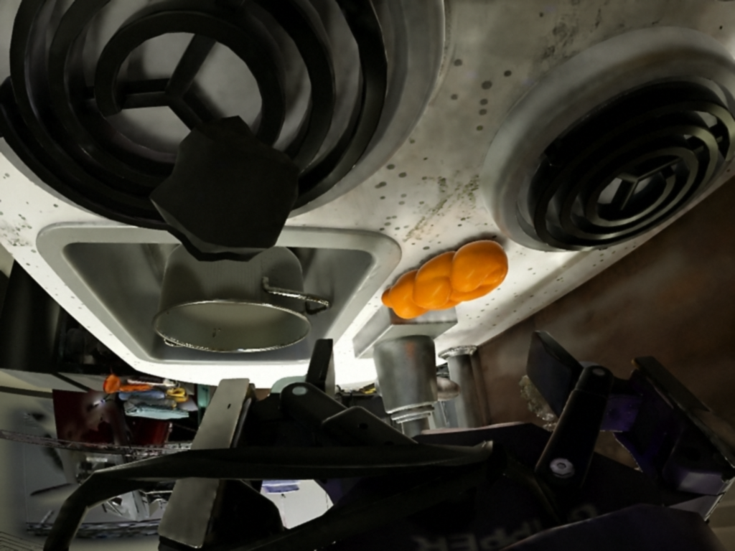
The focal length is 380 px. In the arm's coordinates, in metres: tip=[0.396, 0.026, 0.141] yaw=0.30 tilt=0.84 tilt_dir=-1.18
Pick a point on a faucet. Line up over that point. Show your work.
Faucet: pixel (410, 392)
Spot straight below the gripper: (414, 249)
Offset right in the picture ≈ 0.000 m
Offset up in the picture ≈ -0.096 m
Picture right, in the arm's axes = (cos(yaw), sin(yaw)) = (cos(0.30), sin(0.30)) = (0.955, 0.296)
Picture up, in the arm's axes = (-sin(yaw), cos(yaw)) = (-0.296, 0.955)
Move = offset right × picture right + offset up × picture up = 0.000 × (0.955, 0.296) + (-0.096) × (-0.296, 0.955) = (0.028, -0.092) m
New position = tip + move = (0.396, 0.026) + (0.028, -0.092) = (0.424, -0.066) m
Length of the move = √(0.028² + (-0.092)²) = 0.096 m
Lined up already (within 0.02 m)? 0.096 ≥ 0.02, so no
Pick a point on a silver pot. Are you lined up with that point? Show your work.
Silver pot: pixel (232, 299)
Spot straight below the gripper: (414, 249)
Offset right in the picture ≈ -0.109 m
Offset up in the picture ≈ -0.052 m
Picture right, in the arm's axes = (cos(yaw), sin(yaw)) = (cos(0.30), sin(0.30)) = (0.955, 0.296)
Picture up, in the arm's axes = (-sin(yaw), cos(yaw)) = (-0.296, 0.955)
Move = offset right × picture right + offset up × picture up = -0.109 × (0.955, 0.296) + (-0.052) × (-0.296, 0.955) = (-0.089, -0.082) m
New position = tip + move = (0.396, 0.026) + (-0.089, -0.082) = (0.307, -0.056) m
Length of the move = √((-0.089)² + (-0.082)²) = 0.121 m
Lined up (within 0.02 m)? 0.121 ≥ 0.02, so no
